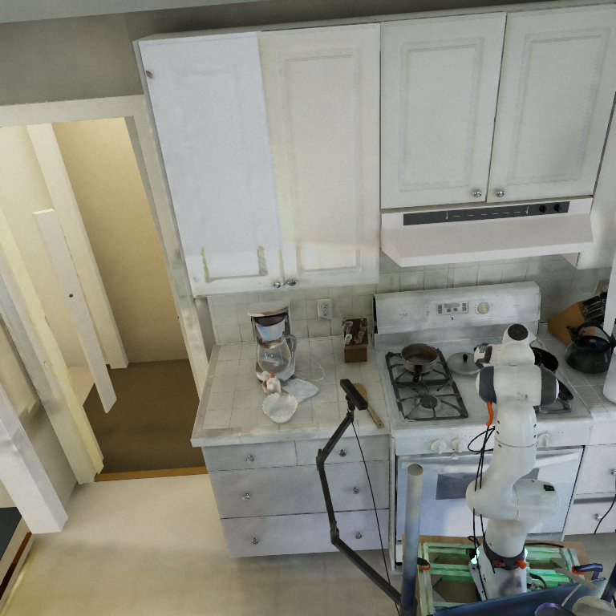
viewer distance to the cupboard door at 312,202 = 1.9 m
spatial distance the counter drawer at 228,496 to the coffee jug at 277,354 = 0.6 m
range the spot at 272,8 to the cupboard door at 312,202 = 0.7 m
